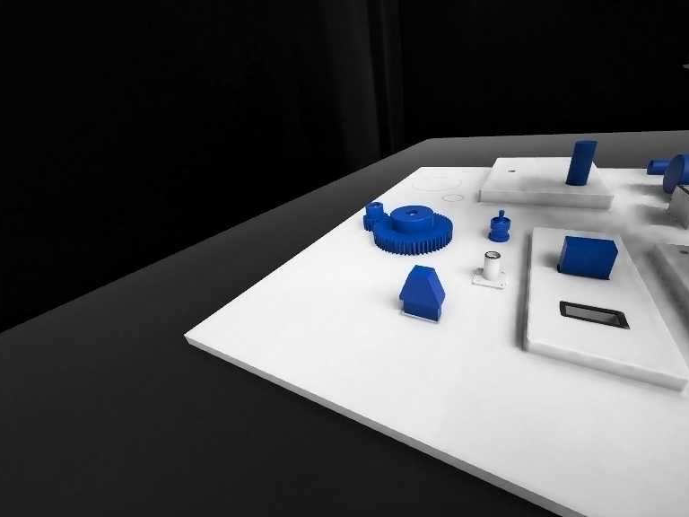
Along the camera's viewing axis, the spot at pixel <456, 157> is 473 mm out.
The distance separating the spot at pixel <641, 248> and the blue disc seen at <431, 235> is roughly 134 mm.
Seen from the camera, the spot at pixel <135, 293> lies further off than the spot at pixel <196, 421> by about 104 mm.
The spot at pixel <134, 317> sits 197 mm from the camera.
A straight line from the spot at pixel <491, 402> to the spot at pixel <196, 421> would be 114 mm long.
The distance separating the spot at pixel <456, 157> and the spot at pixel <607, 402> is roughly 474 mm.
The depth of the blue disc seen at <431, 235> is 189 mm.
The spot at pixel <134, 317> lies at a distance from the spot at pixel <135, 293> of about 35 mm.
